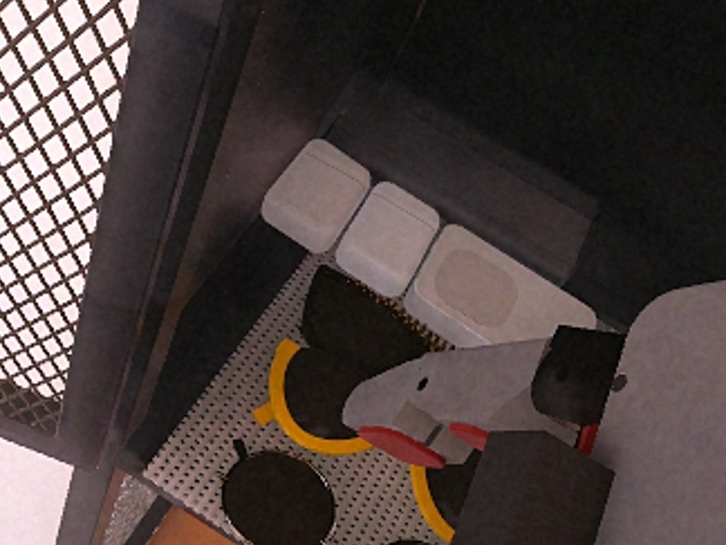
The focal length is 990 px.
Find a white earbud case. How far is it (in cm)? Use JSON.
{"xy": [308, 185], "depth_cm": 53.4}
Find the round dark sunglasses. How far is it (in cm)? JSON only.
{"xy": [292, 521], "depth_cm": 41.4}
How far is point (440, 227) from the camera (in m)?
0.57
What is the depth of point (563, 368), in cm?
28.4
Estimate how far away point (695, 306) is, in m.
0.25
